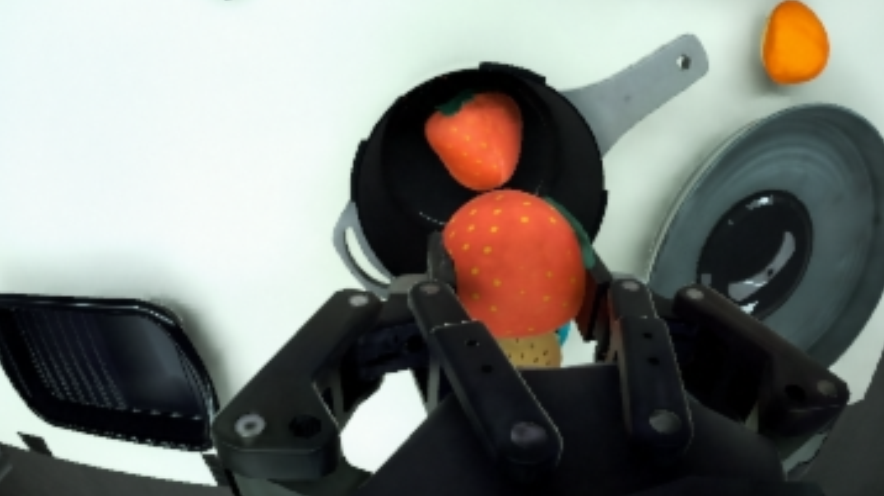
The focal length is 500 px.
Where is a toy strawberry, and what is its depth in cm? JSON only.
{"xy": [497, 282], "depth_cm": 13.9}
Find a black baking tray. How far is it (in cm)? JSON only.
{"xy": [124, 398], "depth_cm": 38.3}
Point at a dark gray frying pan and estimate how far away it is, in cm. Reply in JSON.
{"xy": [808, 139], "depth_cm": 26.6}
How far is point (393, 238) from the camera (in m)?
0.26
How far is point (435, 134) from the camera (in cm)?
24.8
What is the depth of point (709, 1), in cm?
25.1
